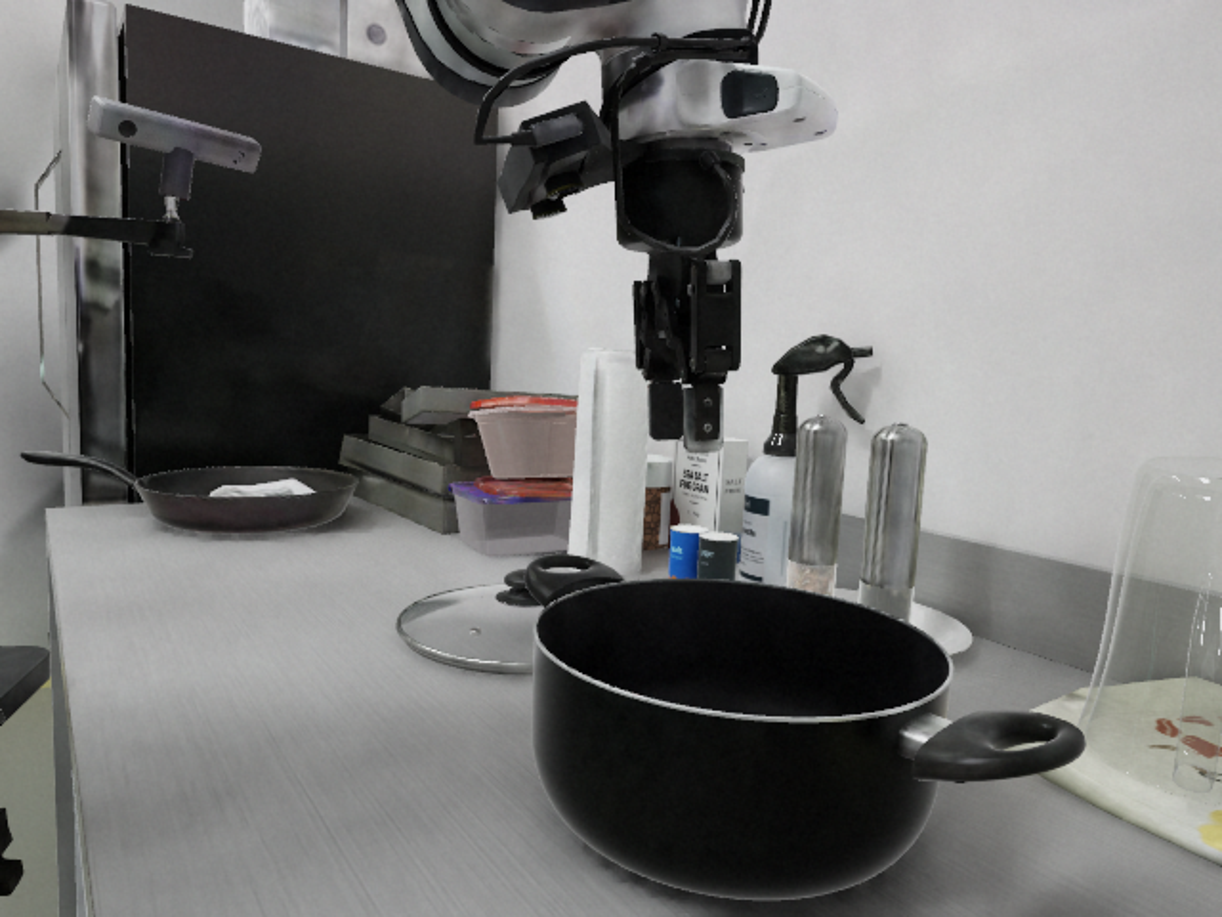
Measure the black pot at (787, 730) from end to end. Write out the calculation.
True size ≈ 23.0 cm
Opposite edges: (532, 708), (1004, 779)
Size in the image = √((1004 − 532)² + (779 − 708)²) = 477 px
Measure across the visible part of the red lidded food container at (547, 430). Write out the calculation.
True size ≈ 9.4 cm
Opposite edges: (523, 407), (523, 477)
Size in the image = 477 − 407 = 70 px
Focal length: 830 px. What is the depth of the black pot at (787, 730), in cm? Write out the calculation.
Distance from the camera = focal length × true size / size in the image = 830 × 23.0 / 477 = 40.0 cm
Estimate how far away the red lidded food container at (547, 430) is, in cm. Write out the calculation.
Distance from the camera = focal length × true size / size in the image = 830 × 9.4 / 70 = 111.5 cm
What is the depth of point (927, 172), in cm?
89.8
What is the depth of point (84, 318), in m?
1.290
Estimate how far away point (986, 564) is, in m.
0.837
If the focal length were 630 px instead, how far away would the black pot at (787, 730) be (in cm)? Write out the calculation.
Distance from the camera = focal length × true size / size in the image = 630 × 23.0 / 477 = 30.4 cm
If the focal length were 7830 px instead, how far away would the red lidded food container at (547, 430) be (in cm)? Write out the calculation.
Distance from the camera = focal length × true size / size in the image = 7830 × 9.4 / 70 = 1051.5 cm
